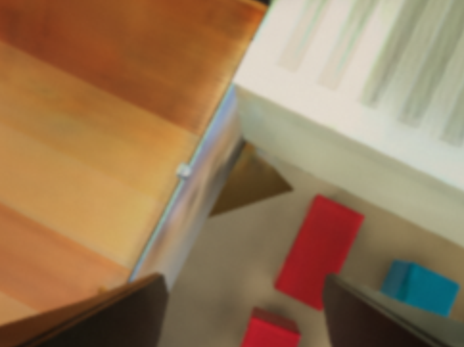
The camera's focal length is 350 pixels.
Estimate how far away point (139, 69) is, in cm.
14.7
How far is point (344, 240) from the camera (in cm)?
19.9
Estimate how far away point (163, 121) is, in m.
0.144
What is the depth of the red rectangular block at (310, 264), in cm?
20.0
